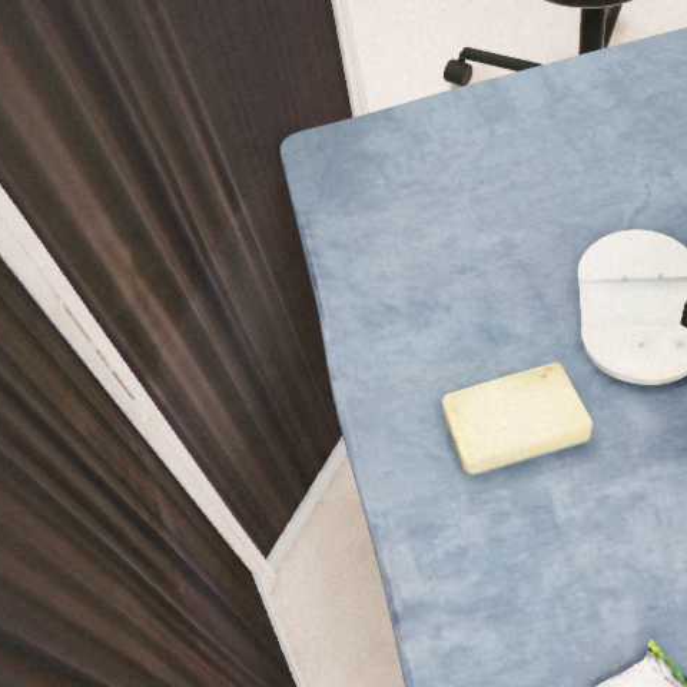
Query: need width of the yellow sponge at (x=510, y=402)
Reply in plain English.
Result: I'd estimate 0.076 m.
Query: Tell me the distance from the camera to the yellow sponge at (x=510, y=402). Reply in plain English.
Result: Estimated at 0.778 m.
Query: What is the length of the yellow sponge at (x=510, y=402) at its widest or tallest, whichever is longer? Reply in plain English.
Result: I'd guess 0.117 m.
